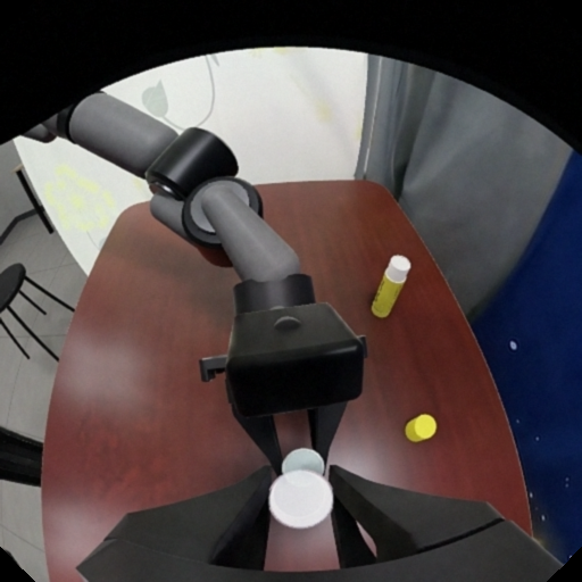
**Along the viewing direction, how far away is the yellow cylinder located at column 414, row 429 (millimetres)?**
About 219 millimetres

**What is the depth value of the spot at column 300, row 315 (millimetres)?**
About 99 millimetres

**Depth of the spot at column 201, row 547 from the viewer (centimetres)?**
About 2.5 centimetres

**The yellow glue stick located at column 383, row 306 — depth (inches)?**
About 12.2 inches

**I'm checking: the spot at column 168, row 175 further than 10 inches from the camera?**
Nope

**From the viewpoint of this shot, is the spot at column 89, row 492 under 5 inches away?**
Nope

